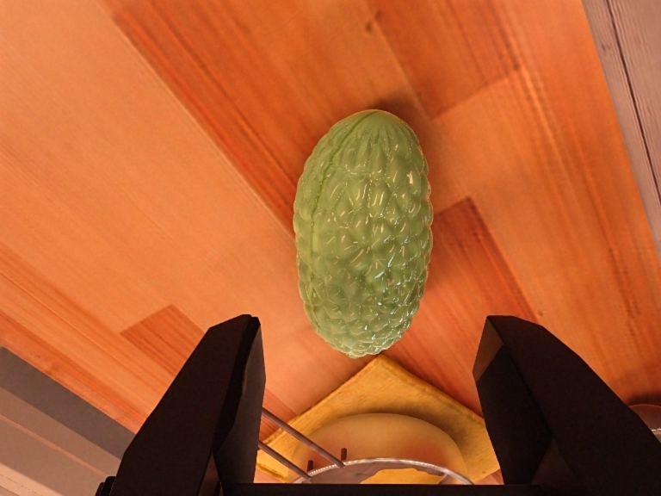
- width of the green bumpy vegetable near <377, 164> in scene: 3.8 cm
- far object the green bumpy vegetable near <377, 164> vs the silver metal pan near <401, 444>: the silver metal pan
